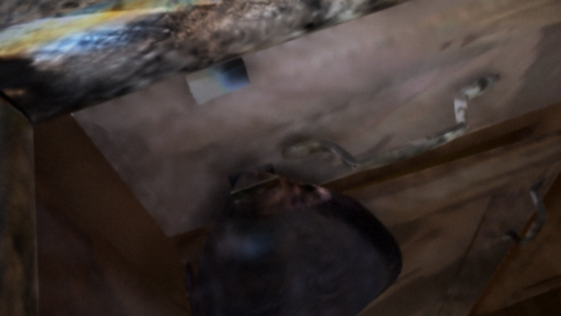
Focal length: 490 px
* **the point at x=294, y=251 camera distance (cm):** 29.2
* **distant one of the point at x=434, y=294, the point at x=353, y=167:** point at x=434, y=294
* **distance from camera to the point at x=499, y=190 (cm):** 38.3
* **spatial distance the point at x=434, y=294 to the point at x=294, y=189 (cm):** 41.6
* **the point at x=493, y=80 depth value (cm):** 26.6
* **lens-to-point at x=295, y=136 distance (cm):** 26.5
* **distance the point at x=294, y=251 to the point at x=353, y=167 (cm):** 7.1
* **the point at x=294, y=189 depth estimate (cm):** 27.0
